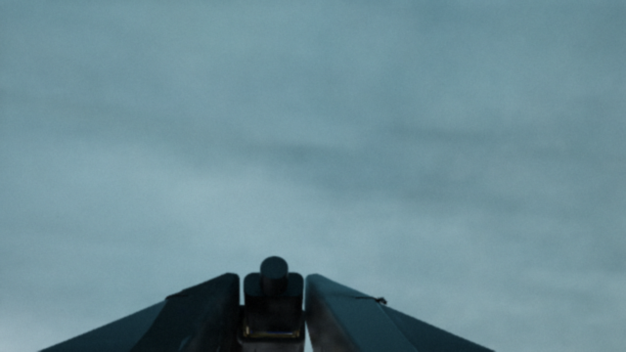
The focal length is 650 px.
For the point at (234, 344) and the point at (79, 308), whose distance to the camera is larger?
The point at (79, 308)
Is the point at (9, 52) farther from the camera than the point at (458, 258), or is it the other way around?
The point at (458, 258)
please estimate depth for the point at (193, 89)
16.9 centimetres
What depth would a depth sensor at the camera report for the point at (481, 251)?
23.4 centimetres
distance from camera to the point at (186, 110)?
17.5 centimetres
Give an estimate of the distance between the point at (458, 258) and the point at (193, 89).
12.1 centimetres
